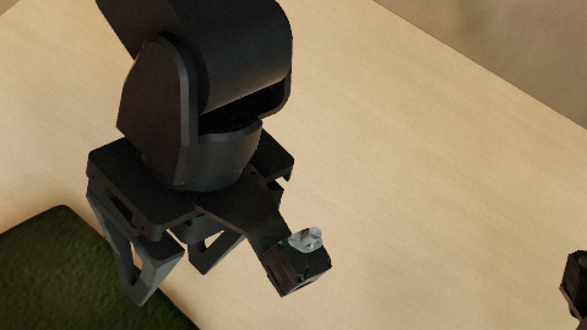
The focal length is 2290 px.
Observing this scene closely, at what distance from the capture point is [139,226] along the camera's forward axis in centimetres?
123.6

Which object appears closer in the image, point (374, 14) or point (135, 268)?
point (135, 268)

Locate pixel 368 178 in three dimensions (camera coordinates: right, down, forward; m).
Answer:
(0.047, 0.008, 1.432)

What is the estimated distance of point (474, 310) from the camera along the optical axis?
136.9cm

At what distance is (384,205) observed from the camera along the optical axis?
1418 mm

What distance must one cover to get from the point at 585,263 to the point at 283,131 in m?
0.31

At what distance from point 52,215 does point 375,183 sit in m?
0.20

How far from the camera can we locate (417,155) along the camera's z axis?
144.5cm

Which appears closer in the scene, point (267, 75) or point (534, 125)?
point (267, 75)

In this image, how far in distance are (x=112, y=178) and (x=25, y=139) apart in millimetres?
213

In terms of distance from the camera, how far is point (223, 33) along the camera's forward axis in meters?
1.18

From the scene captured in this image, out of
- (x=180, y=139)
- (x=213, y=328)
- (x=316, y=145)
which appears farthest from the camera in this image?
(x=316, y=145)

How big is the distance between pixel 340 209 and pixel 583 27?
1.17 metres

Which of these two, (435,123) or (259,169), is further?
(435,123)

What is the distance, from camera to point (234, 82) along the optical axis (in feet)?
3.91

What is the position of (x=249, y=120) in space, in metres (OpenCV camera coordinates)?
(-0.024, -0.024, 1.224)

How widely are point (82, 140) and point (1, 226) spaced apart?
0.08m

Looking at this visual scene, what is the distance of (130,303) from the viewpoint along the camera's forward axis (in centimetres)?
134.7

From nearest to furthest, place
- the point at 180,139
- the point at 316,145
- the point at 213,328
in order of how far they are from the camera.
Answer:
the point at 180,139 < the point at 213,328 < the point at 316,145

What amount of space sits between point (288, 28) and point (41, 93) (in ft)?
1.01

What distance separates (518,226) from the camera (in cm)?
141.1

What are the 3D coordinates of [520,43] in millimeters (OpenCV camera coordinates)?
(248, -133, 2516)

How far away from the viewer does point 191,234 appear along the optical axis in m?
1.25
